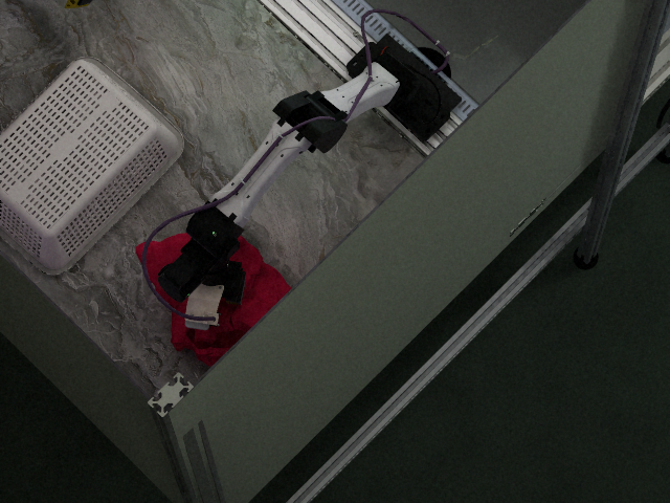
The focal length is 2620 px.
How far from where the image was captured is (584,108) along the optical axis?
4.275 m

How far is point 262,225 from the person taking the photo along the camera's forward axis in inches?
180.84

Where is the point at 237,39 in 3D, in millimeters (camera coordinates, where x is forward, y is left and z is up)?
(4692, 175, 380)

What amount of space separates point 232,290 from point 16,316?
1.368 feet

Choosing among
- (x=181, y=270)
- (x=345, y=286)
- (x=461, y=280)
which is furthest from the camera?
(x=461, y=280)

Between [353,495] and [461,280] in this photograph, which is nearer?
[461,280]

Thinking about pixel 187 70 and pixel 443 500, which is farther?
pixel 443 500

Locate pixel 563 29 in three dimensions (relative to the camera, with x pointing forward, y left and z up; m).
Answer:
(3.716, -0.325, 0.314)

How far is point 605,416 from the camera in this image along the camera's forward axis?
5287 millimetres

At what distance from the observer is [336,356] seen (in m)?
4.188

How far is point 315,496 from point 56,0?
3.591 ft

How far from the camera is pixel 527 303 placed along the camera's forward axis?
5355mm

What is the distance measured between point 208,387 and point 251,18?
1233 mm

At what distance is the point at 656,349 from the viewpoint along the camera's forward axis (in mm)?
5325

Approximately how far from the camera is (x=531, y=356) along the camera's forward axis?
5.324m

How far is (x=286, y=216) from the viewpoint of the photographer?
15.084ft

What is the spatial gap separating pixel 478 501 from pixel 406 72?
110.3 cm
